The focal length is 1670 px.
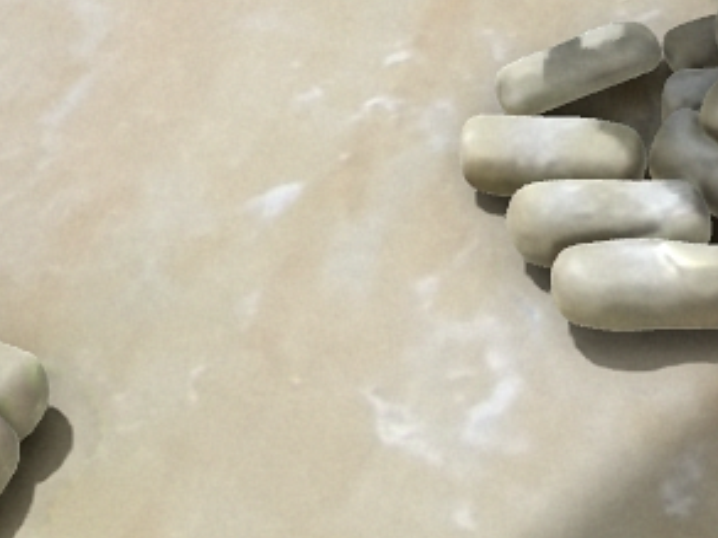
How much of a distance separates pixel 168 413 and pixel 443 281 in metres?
0.100

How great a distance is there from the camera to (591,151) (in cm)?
55.9

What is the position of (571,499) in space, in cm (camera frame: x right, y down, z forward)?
(6.4, 6.9, 50.5)

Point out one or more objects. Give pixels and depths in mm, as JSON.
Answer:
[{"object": "dough roll", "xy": [554, 74], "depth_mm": 584}]

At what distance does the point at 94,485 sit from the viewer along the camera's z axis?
52.3cm

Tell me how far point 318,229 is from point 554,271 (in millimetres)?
90

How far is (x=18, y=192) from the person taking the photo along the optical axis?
1.970 feet

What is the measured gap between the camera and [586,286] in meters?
0.525

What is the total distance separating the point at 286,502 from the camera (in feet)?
1.684

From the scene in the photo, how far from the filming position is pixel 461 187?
58.5 centimetres

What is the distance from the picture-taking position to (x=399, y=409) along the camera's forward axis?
1.740 feet

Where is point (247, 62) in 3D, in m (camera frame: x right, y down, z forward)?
(-0.042, -0.078, 0.632)

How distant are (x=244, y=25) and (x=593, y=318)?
20.0 cm

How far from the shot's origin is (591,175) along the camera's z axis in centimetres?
55.8
